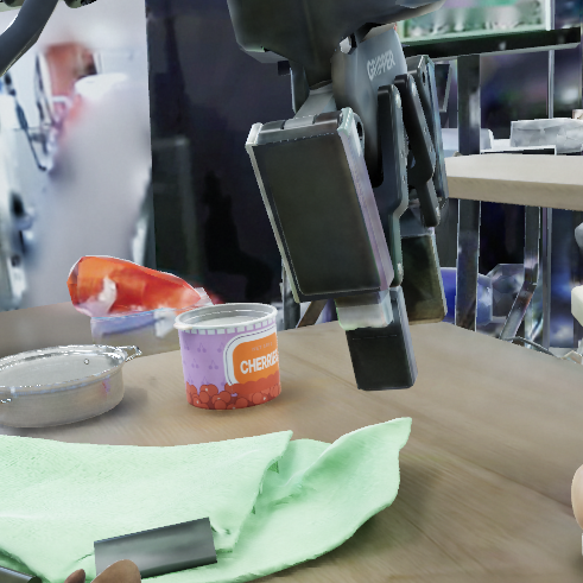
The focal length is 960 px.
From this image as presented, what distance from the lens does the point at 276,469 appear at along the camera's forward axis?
478 mm

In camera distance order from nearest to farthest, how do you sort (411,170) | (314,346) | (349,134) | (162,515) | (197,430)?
(349,134), (411,170), (162,515), (197,430), (314,346)

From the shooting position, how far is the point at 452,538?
0.41 m

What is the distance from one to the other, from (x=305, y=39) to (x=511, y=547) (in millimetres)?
224

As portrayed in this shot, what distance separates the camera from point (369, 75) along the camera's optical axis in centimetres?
32.2

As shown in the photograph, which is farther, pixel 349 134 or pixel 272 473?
pixel 272 473

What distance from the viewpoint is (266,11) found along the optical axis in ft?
1.02

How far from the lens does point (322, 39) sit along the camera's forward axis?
304 mm

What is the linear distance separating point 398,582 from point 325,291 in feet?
0.45

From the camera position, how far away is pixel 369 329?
336 mm

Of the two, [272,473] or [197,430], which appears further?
[197,430]

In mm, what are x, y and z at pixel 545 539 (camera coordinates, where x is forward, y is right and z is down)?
(401, 107, 104)

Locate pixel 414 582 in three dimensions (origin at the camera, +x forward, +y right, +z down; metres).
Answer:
(0.374, 0.049, 0.114)

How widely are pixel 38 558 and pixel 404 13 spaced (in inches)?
10.07

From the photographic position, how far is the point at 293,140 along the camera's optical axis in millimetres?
284

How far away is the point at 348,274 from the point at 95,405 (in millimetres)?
347

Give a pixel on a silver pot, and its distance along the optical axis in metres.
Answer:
(69,391), 0.597 metres

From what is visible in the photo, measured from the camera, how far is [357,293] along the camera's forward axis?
0.31 meters
